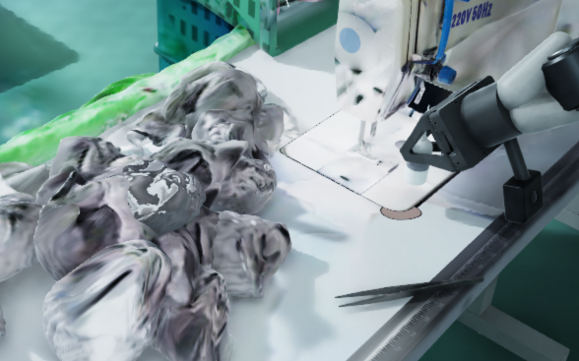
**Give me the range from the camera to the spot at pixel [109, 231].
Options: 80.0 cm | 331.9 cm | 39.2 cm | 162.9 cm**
80.0 cm

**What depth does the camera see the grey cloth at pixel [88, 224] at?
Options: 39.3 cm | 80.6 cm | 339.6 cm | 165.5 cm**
80.6 cm

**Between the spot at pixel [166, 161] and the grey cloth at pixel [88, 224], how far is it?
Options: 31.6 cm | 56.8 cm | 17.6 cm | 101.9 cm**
17.6 cm

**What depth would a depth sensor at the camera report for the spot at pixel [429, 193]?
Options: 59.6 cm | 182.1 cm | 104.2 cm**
104.2 cm

